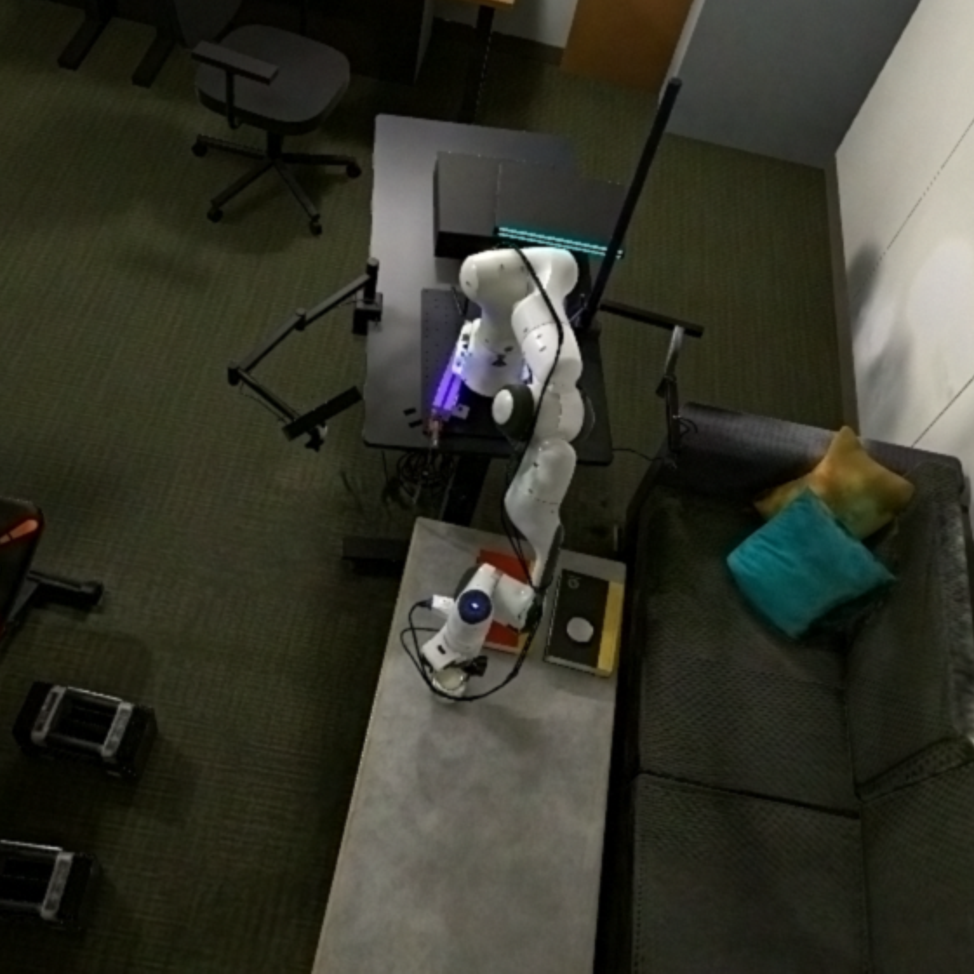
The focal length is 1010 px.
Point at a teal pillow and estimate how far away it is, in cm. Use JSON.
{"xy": [813, 576], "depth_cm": 247.4}
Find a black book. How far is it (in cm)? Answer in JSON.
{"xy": [599, 658], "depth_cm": 238.1}
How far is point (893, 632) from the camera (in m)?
2.402
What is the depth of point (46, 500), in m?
2.942
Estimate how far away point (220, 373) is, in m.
3.299
